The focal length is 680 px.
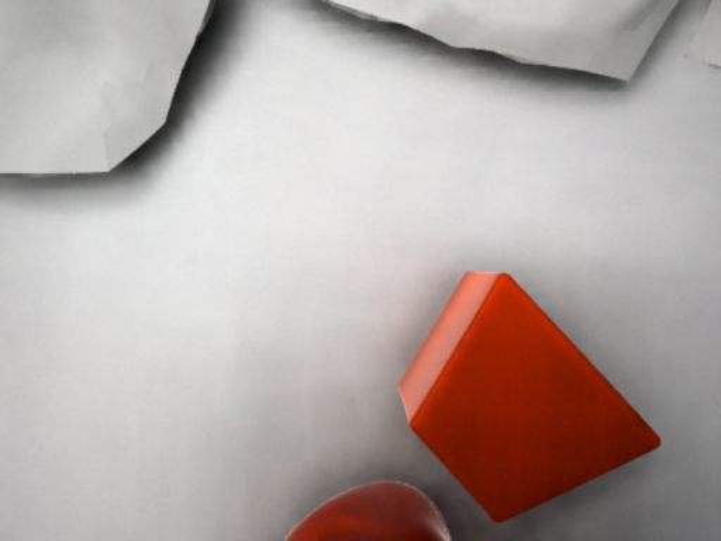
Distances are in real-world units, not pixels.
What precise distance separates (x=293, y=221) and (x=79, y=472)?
0.078 metres

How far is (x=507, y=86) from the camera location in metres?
0.158

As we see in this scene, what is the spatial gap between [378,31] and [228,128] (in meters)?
0.041

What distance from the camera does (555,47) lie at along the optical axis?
0.141 meters

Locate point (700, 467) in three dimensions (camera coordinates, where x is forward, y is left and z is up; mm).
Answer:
(160, -80, -46)

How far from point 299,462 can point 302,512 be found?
0.038ft

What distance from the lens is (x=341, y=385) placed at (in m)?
0.160

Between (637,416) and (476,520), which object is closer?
(637,416)

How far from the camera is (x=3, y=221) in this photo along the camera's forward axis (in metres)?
0.160

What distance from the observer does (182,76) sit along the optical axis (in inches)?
6.26

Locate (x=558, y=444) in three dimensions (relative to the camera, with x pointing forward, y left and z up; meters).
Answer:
(0.119, -0.034, -0.030)

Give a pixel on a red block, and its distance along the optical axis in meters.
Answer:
[511, 407], 0.119 meters

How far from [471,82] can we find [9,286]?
0.118 m

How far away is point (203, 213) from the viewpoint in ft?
0.524

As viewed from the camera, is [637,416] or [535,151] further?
[535,151]

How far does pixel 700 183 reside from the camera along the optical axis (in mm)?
159

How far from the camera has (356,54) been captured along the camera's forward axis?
0.159 m
